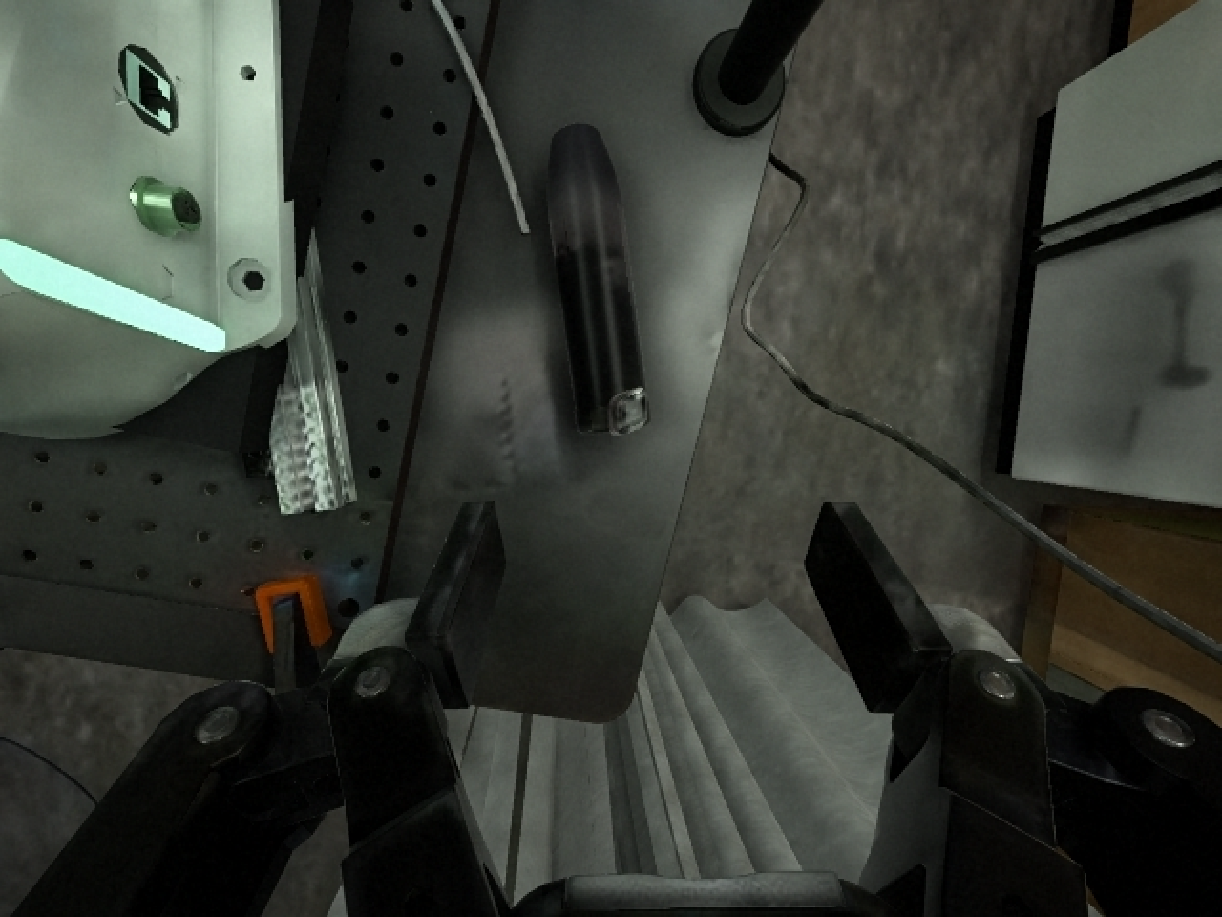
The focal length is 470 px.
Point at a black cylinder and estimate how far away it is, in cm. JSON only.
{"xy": [598, 375], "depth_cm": 23.2}
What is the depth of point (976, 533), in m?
1.197
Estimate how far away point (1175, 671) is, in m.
0.889
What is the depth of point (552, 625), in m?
0.284
